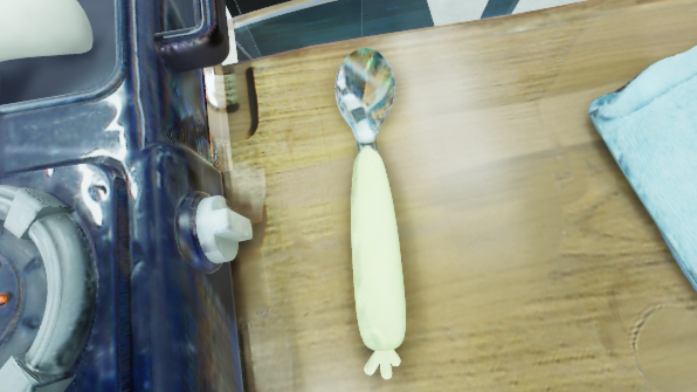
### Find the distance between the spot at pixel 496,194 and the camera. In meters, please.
0.16

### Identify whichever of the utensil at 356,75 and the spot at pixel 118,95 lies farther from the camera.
utensil at 356,75

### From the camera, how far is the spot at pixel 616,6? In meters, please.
0.18

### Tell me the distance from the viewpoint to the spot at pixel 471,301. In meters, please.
0.15

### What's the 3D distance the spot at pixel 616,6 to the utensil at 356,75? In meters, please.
0.16

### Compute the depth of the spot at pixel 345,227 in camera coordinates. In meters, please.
0.16

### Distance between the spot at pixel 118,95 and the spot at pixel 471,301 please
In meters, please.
0.17

